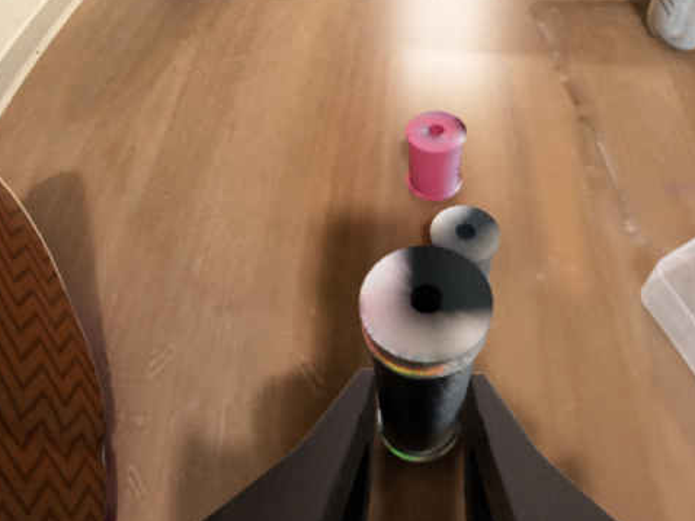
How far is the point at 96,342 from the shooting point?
0.510ft

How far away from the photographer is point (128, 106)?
21.1cm

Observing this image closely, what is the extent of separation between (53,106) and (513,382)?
23.1 centimetres

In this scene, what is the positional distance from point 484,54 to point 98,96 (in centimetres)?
17.3

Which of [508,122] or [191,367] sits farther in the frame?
[508,122]

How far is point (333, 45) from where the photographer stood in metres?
0.214

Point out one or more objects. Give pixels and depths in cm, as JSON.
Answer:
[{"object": "large black thread spool", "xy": [435, 326], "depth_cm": 7.5}, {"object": "pink-red thread spool", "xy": [429, 178], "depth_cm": 15.7}]

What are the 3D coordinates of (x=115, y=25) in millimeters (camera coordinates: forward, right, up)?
(251, -129, 124)

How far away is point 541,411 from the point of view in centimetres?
12.8

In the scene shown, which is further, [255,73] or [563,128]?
[255,73]

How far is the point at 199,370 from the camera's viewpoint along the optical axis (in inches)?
5.78

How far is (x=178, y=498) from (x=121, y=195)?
10.9 cm

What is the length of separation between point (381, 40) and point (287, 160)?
7.5 cm

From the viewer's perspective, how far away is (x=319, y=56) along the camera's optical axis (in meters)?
0.212

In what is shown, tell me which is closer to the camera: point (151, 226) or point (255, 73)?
point (151, 226)

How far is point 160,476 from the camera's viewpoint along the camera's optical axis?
0.132 m

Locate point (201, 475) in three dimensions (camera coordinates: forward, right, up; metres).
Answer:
(0.131, -0.040, -0.057)

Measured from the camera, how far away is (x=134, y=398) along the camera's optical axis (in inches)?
5.70
